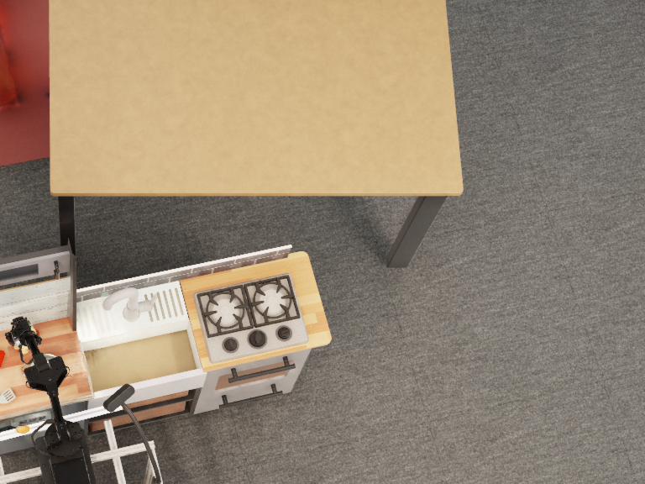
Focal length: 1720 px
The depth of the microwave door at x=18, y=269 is 4.42 meters.
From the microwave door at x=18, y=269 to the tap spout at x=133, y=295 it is 0.39 meters.
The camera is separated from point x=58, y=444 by 4.57 meters.
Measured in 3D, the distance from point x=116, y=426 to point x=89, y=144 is 0.95 meters.
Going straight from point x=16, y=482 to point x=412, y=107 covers 1.63 meters.
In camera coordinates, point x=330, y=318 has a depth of 5.52 meters.
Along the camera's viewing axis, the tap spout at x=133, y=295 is 4.69 meters out.
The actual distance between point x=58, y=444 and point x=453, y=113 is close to 1.49 meters.
